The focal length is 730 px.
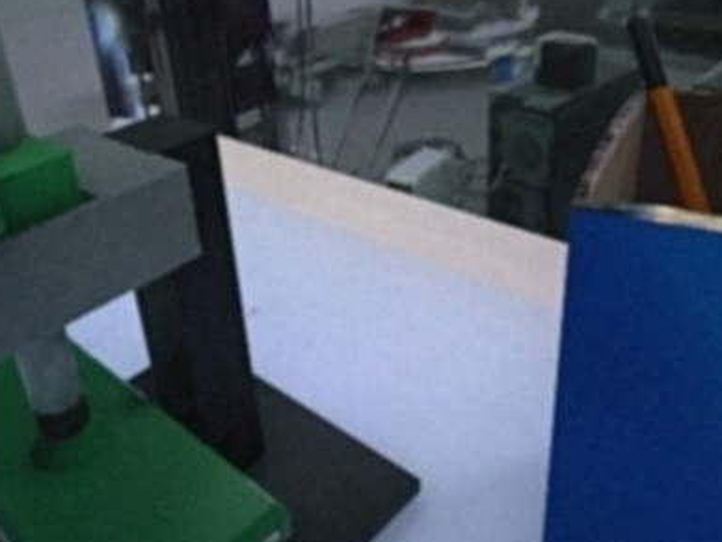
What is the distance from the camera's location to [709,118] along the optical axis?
24.9 centimetres

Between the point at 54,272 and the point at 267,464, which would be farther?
the point at 267,464

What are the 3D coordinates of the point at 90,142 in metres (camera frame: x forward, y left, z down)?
(0.241, 0.093, -0.044)

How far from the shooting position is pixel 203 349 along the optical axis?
276 mm

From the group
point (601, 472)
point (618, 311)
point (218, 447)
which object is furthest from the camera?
point (218, 447)

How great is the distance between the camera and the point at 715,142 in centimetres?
25.2

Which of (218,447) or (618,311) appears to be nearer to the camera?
(618,311)

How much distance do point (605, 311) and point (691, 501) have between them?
0.191 ft

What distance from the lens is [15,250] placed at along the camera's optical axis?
18.6 cm

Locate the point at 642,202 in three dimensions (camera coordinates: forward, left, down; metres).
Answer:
(0.274, -0.101, -0.026)

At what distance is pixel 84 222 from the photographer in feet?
0.654

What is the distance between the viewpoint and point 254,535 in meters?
0.233

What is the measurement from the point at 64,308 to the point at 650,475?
6.57 inches

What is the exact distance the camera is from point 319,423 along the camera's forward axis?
34.1 centimetres

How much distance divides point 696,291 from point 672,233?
0.015m

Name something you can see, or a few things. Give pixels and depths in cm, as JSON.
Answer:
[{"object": "stand", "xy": [185, 269], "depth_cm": 25.6}]

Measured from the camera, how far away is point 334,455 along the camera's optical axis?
325 mm

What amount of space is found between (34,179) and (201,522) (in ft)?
0.383
